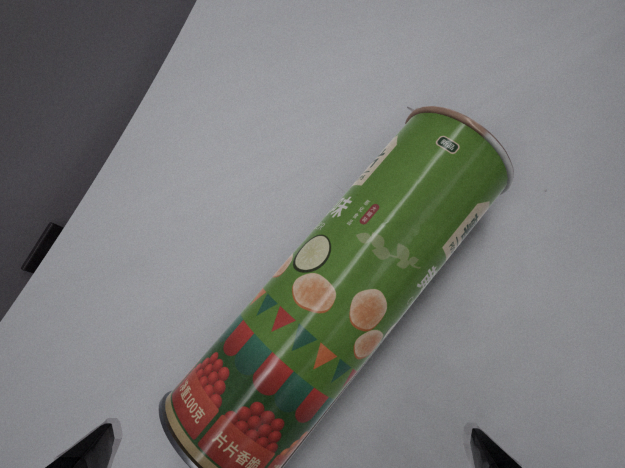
Please report the distance between the lens and the spot at pixel (273, 353). Use cm.
About 17.3cm.
nearer the camera? the spot at pixel (292, 105) or the spot at pixel (231, 297)
The spot at pixel (231, 297).
As seen in the photo, which lies farther from the camera: the spot at pixel (86, 403) or the spot at pixel (19, 175)?
The spot at pixel (19, 175).
The spot at pixel (461, 25) vs the spot at pixel (448, 260): is the first one farther from the camera? Write 1 for yes and 0 for no.
1
Distance, the spot at pixel (448, 260) to the spot at pixel (292, 105)? Use cm.
About 16.2cm.
Between the spot at pixel (86, 403) and the spot at pixel (273, 353), what's the distance? Use cm.
About 16.1cm.
